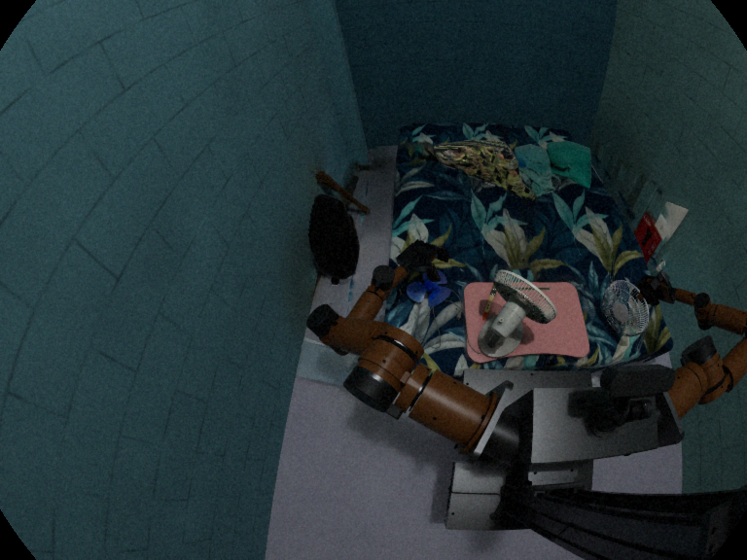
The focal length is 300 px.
**Question:** Report the point-to-point distance between the white flat panel at (675,214) and the black backpack at (338,237). In centimeters, please. Roughly is fine. Format: JSON
**Answer:** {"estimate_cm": 204}

**Question:** What is the real-world size of the black backpack at its longest, in centimeters? Roughly is fine. Format: JSON
**Answer:** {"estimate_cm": 52}

**Question:** Give me the width of the black backpack, please. In centimeters, please. Roughly is fine. Format: JSON
**Answer:** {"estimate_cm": 28}

**Question:** What distance separates the black backpack from the camera, in centimeters? Roughly is fine. Format: JSON
**Answer:** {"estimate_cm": 159}

